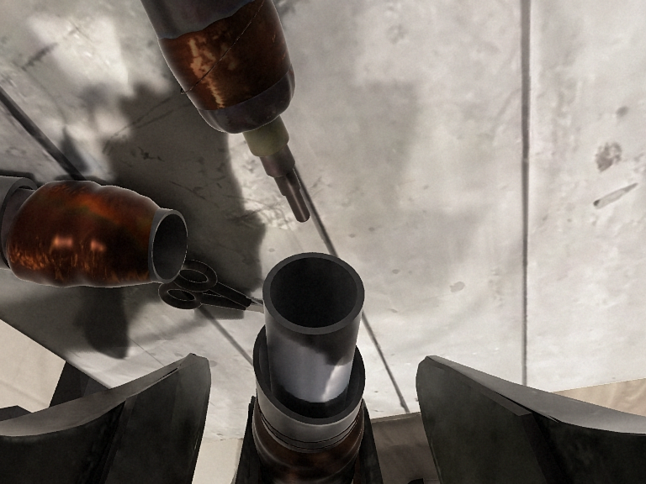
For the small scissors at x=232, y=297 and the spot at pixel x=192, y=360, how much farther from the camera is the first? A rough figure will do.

5 in

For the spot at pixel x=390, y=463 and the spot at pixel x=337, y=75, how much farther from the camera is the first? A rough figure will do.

51 in

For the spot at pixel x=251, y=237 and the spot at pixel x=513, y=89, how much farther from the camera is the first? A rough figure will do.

2 in

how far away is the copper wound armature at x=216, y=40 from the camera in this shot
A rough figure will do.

4 in

